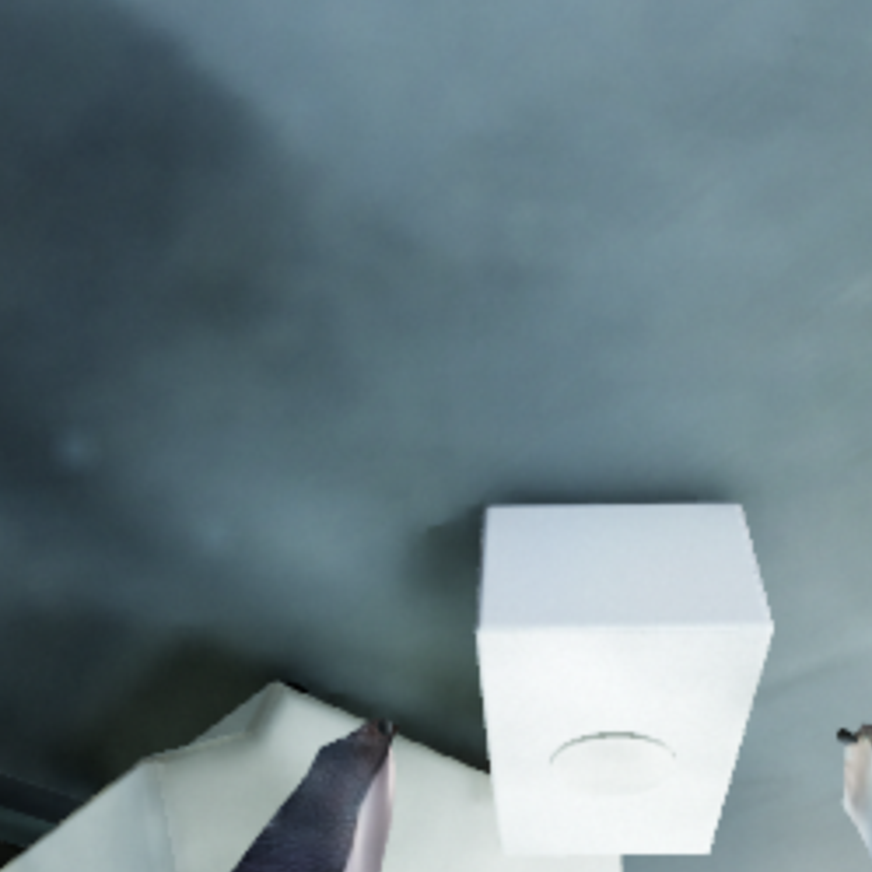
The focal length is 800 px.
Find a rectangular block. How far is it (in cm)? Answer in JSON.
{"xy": [590, 761], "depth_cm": 12.1}
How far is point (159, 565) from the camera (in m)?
0.131
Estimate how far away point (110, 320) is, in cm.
10.0
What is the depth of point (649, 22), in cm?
7.8
